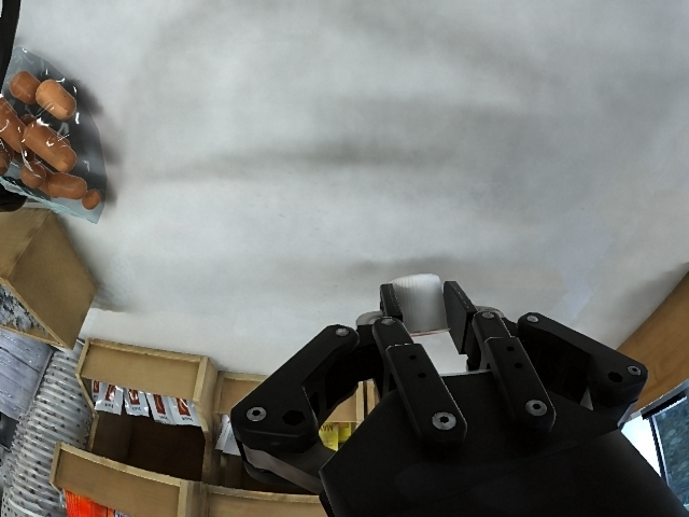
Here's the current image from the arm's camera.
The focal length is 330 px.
Who's closer to the camera, pixel 605,196 or pixel 78,465?
pixel 605,196
Is the hot sauce sachet at 166,416 less than 20 inches from the camera? Return a boolean.
true
Measure how far pixel 605,196 and the hot sauce sachet at 166,416 are from each other.
17.3 inches
What's the distance from my viewpoint to pixel 654,225?
6.8 inches
Where along the depth axis is pixel 478,16, counting from the camera?
3.8 inches
